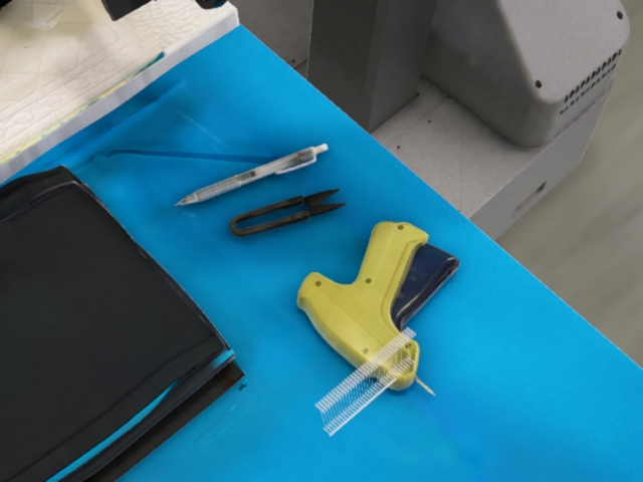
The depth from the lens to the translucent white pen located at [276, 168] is 1057 mm.
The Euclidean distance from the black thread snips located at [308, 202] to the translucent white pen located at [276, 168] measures 43 mm.
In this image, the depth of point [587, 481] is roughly 936 mm.
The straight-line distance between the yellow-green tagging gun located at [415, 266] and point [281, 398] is 158 mm.
